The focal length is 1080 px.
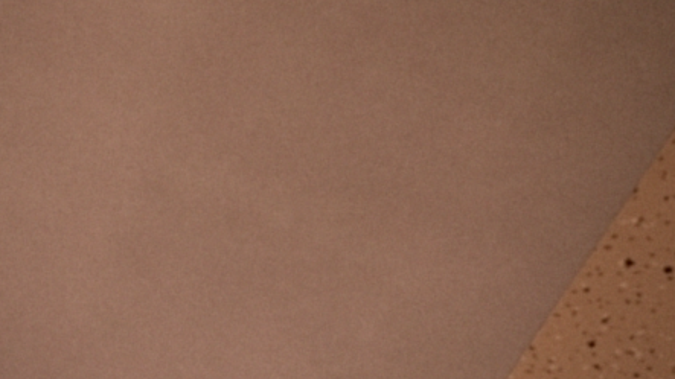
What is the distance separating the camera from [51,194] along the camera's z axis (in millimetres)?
301

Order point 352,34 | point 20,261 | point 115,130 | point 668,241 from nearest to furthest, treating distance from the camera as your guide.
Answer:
point 352,34 → point 115,130 → point 20,261 → point 668,241

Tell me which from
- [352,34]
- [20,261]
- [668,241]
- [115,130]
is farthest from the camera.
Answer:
[668,241]

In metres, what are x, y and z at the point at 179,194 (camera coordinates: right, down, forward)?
(-0.043, 0.001, 0.293)

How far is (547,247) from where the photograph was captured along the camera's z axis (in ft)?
0.93

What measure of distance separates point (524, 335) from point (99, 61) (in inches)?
5.38

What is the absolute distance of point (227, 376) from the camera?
0.33 m

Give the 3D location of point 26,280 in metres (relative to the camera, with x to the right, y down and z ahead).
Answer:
(-0.093, 0.027, 0.321)

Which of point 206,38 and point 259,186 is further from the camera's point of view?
point 259,186

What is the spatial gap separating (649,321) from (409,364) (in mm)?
1143

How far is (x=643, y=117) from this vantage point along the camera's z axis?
25.7 cm

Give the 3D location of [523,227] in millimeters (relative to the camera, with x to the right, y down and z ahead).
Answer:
(48, 10, 280)

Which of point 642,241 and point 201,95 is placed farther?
point 642,241

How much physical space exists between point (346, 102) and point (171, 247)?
0.235 ft

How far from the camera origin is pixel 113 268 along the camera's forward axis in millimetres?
312

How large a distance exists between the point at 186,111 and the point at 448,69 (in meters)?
0.07

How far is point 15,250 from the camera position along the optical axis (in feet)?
1.03

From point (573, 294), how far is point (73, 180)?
1156mm

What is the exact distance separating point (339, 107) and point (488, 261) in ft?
0.19

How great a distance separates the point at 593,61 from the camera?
251 millimetres

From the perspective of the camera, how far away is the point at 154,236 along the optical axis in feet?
0.99

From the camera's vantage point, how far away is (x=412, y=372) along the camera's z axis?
1.032 ft

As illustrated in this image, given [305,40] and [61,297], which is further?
[61,297]
